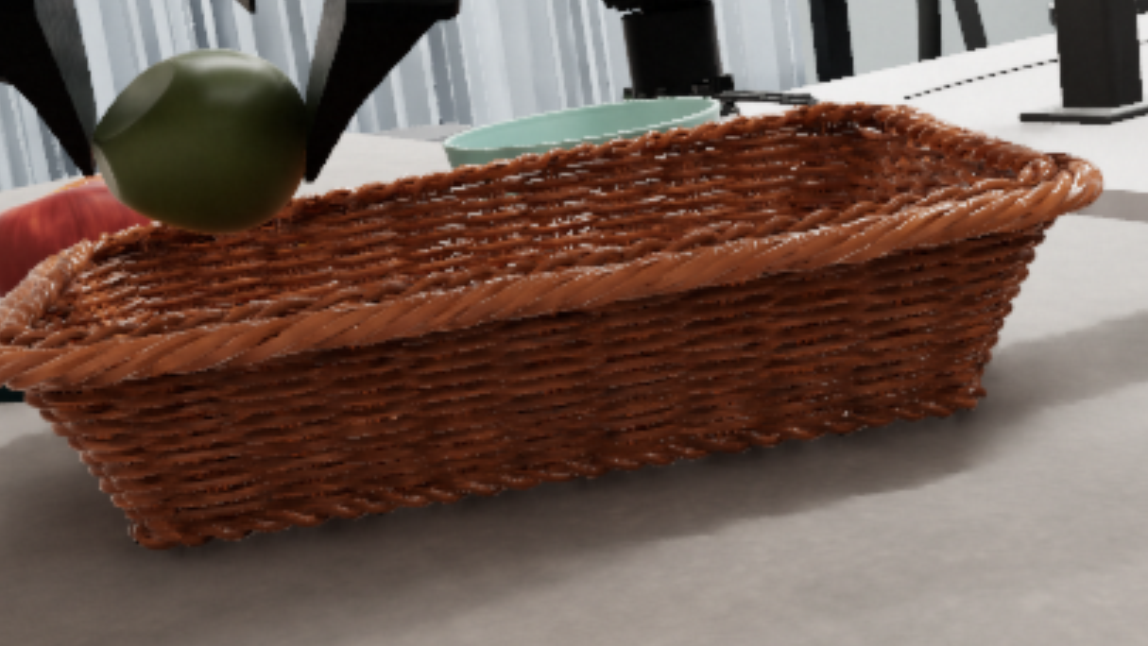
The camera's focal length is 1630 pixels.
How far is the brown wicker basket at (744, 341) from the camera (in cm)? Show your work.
True size ≈ 25.2 cm
Edges: (31, 407), (1042, 231)
Size in the image = √((1042 - 31)² + (407 - 231)²) = 1026 px
Depth = focal length · true size / size in the image = 1630 · 25.2 / 1026 = 40.0 cm
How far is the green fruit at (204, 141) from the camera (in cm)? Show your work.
True size ≈ 5.9 cm
Edges: (90, 141), (305, 141)
Size in the image = 305 - 90 = 215 px
Depth = focal length · true size / size in the image = 1630 · 5.9 / 215 = 44.7 cm
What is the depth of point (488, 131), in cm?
75.3
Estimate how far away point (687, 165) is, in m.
0.569
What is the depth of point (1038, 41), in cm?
121.9
